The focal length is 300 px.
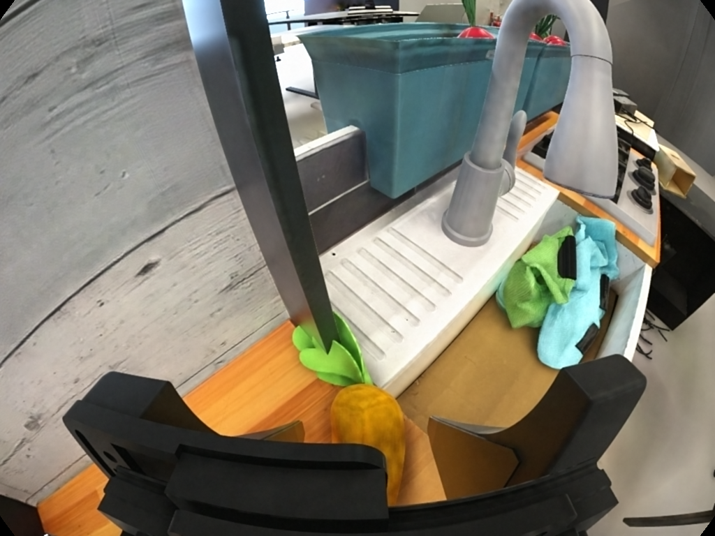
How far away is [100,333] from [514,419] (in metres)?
0.324

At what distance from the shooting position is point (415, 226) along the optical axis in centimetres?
27.4

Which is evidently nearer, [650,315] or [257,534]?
[257,534]

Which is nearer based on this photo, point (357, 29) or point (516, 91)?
point (516, 91)

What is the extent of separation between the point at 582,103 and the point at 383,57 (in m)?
0.104

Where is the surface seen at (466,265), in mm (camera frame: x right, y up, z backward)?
(92, 2, -243)

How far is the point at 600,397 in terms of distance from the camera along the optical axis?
0.037 meters

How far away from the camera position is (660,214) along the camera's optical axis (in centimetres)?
61.6

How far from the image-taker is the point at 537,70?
263mm

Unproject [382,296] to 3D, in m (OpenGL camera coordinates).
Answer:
(0.019, -0.022, -0.229)

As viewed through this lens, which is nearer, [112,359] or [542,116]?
[112,359]

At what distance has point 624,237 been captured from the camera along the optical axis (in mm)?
262

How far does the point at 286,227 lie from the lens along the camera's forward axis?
107 mm

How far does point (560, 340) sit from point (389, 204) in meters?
0.224

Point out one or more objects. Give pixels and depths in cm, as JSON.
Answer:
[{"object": "gray faucet", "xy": [577, 150], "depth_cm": 9.3}, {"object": "light blue cloth", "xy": [573, 329], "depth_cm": 26.7}, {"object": "green cloth", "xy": [557, 263], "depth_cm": 25.7}]

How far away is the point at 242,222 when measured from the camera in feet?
0.465

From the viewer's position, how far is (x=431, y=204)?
29.4 cm

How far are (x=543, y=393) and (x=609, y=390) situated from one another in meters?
0.269
